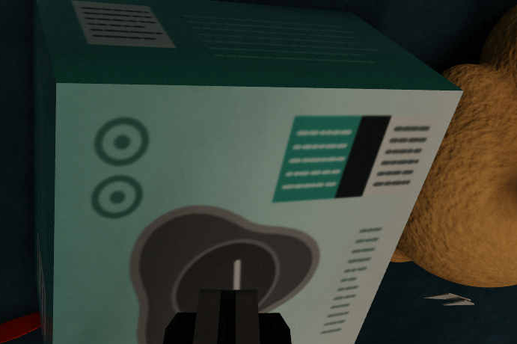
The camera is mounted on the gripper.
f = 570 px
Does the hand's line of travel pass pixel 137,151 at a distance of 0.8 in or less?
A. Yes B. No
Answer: B. No
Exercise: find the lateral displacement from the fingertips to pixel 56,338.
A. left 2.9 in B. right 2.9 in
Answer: A. left 2.9 in
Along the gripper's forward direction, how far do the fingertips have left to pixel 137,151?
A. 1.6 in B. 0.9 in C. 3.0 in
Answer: C. 3.0 in
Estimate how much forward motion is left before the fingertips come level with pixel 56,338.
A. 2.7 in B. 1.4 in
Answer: A. 2.7 in
